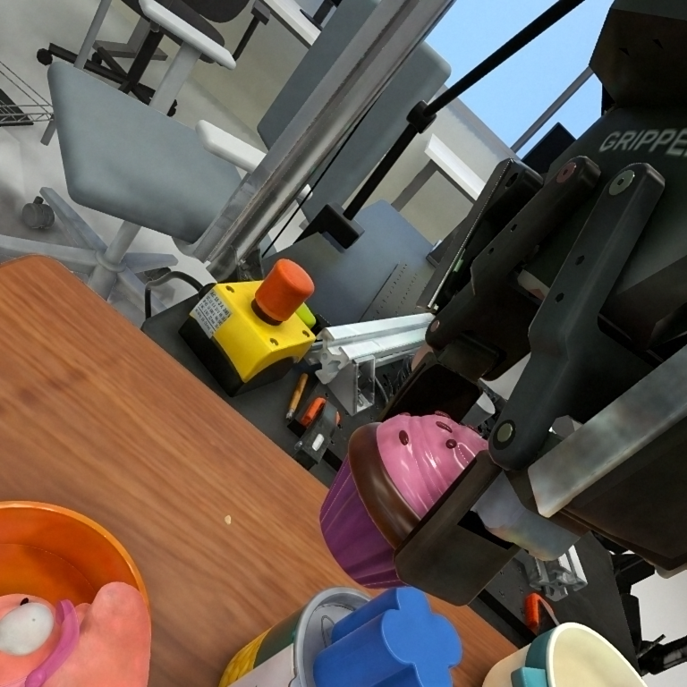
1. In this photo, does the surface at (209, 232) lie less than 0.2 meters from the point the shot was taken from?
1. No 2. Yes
1. No
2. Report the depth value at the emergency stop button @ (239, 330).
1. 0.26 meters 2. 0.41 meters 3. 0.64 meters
2. 0.41 meters
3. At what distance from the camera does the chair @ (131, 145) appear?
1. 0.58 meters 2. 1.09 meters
2. 1.09 meters
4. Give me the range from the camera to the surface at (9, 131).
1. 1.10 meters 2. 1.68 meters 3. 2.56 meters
2. 1.68 meters
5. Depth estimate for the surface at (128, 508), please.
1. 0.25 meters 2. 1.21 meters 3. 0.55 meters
1. 0.25 meters
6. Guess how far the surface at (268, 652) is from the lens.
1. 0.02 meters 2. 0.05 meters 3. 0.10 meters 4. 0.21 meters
4. 0.21 meters
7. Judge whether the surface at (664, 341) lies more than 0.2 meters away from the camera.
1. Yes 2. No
2. No
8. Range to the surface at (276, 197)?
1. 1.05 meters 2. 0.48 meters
2. 0.48 meters
